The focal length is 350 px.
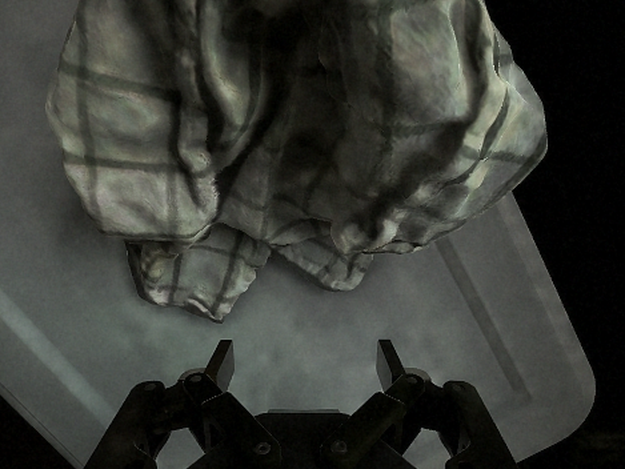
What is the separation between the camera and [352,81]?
0.130 m

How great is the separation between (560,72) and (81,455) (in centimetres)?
54.8

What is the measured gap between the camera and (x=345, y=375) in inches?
11.09

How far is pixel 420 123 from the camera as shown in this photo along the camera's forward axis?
0.121 metres

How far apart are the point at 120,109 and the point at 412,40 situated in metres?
0.124

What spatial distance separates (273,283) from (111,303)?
0.410ft

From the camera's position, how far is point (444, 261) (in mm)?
256

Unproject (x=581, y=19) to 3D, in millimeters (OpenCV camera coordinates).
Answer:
(233, -185, 319)

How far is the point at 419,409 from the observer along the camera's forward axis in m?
0.149

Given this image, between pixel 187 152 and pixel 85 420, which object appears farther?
pixel 85 420

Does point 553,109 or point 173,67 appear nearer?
point 173,67

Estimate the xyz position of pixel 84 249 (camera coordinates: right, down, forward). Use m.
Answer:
(-0.168, 0.012, 0.253)

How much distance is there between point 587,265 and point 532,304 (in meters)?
0.194

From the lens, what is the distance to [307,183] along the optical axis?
182 millimetres

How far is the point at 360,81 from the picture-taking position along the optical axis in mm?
126

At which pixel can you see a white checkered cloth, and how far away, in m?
[232,91], 0.142 m

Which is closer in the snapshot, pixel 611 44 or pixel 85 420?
pixel 85 420

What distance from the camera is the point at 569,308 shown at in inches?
15.69
